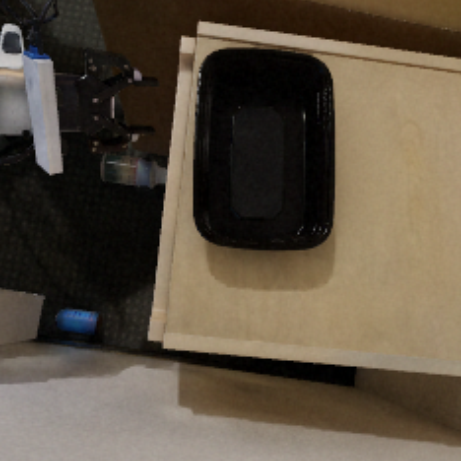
The physical width of the black tray comes out to 153mm.
In the real world, the longest dimension of the black tray is about 224mm.
The segment joining the spray bottle at (x=138, y=168) and the black tray at (x=261, y=188) has a length of 750mm.
